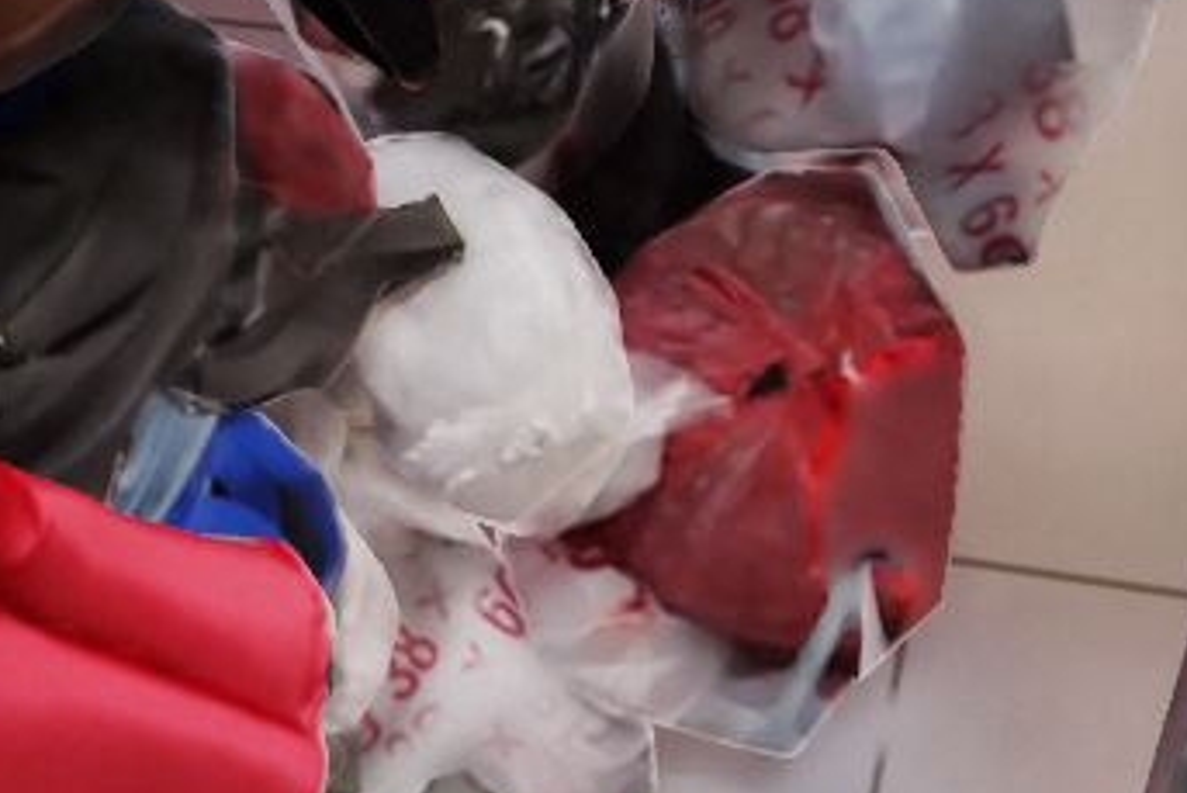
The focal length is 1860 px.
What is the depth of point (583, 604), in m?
1.084
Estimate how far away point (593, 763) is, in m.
1.081
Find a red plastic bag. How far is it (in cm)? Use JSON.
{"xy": [759, 496], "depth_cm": 106.1}
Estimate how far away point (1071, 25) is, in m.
0.965
